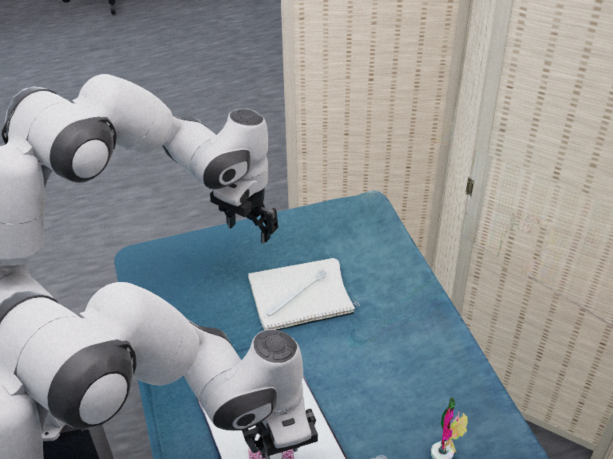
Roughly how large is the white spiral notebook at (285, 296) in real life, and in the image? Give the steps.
Real span ≈ 20.9 cm
Endpoints: (255, 303), (343, 284)
Span in pixels = √((343 − 255)² + (303 − 284)²) = 90 px
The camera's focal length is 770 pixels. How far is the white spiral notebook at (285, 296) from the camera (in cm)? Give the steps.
Distance from the camera = focal length × real span / span in pixels = 770 × 20.9 / 90 = 178.8 cm
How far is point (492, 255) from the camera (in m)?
1.959
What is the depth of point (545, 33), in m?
1.522
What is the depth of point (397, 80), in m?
2.256
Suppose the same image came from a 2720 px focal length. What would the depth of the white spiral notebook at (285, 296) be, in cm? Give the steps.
Distance from the camera = focal length × real span / span in pixels = 2720 × 20.9 / 90 = 631.6 cm
